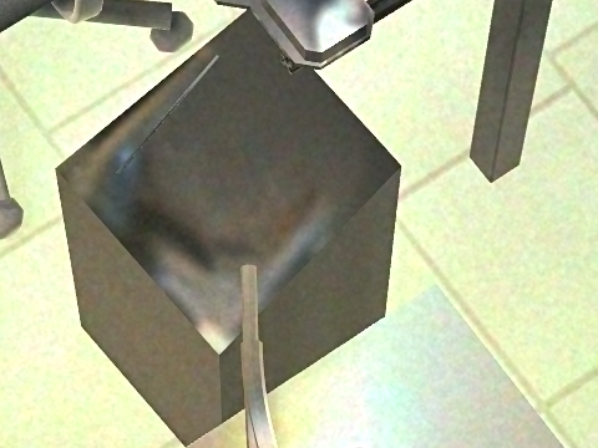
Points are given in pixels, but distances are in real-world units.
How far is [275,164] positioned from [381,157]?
4.77 inches

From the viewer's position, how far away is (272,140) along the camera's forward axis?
10.385 ft

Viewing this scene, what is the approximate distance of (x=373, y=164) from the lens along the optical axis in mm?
3157

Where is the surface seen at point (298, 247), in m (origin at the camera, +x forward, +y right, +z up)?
(3.118, -0.001, -0.026)

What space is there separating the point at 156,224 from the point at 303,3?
368 mm

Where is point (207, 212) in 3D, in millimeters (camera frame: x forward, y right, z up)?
(3129, -103, 13)

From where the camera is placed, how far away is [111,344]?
3.52 metres

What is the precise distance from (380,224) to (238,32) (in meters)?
0.28

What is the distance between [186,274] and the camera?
3.10 meters

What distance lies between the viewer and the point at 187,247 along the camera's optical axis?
10.208 feet

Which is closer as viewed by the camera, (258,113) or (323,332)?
(258,113)

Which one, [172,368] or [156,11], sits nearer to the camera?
[172,368]

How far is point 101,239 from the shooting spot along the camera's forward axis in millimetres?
3194

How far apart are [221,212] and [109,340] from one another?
0.45 meters

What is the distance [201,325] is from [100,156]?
234 millimetres

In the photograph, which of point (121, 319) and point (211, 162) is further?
point (121, 319)

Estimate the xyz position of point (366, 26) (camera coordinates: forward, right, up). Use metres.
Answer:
(2.887, 0.071, 0.205)

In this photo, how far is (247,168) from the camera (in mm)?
3151

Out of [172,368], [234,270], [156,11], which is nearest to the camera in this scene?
[234,270]

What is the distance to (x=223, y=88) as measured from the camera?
319.1 centimetres

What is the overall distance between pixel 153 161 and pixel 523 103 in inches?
23.08

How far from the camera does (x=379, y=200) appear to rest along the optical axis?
10.466 feet

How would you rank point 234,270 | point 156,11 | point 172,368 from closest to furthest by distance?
1. point 234,270
2. point 172,368
3. point 156,11
